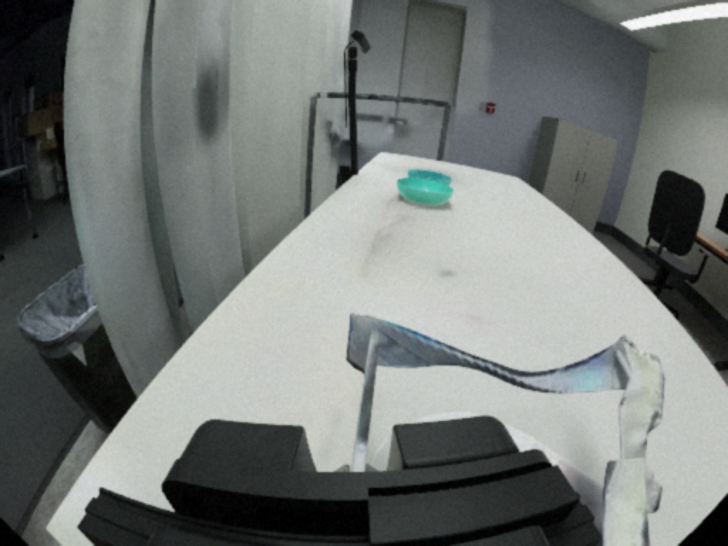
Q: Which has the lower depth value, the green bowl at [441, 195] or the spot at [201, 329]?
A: The spot at [201, 329].
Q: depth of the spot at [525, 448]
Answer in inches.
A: ~4.6 inches.
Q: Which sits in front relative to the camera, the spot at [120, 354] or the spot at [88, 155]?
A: The spot at [88, 155].
